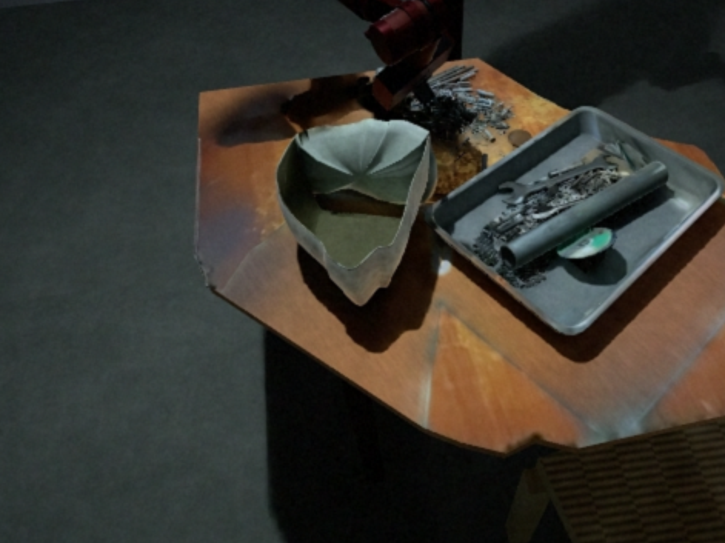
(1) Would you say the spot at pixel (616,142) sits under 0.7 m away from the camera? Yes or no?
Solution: No
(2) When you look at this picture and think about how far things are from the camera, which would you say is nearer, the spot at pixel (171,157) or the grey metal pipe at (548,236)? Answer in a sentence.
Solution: Comparing the spot at pixel (171,157) with the grey metal pipe at (548,236), the nearer to the camera is the grey metal pipe at (548,236).
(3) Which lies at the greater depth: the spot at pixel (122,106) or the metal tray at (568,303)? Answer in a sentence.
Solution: Ranking the spot at pixel (122,106) and the metal tray at (568,303) by depth, the farther comes out as the spot at pixel (122,106).
